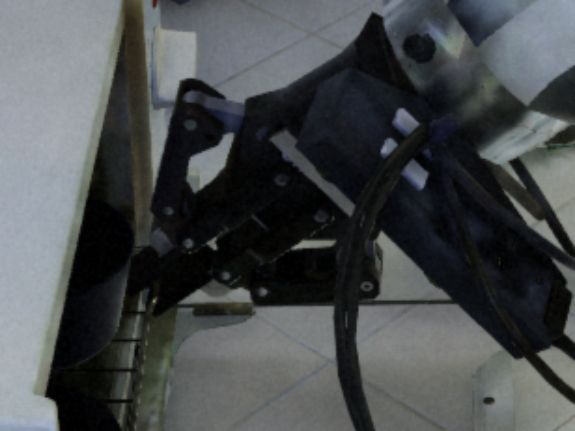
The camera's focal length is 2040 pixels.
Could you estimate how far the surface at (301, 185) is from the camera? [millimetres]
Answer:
879
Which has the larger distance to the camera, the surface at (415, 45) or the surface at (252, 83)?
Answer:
surface at (252, 83)
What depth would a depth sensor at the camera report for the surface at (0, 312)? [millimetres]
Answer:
712
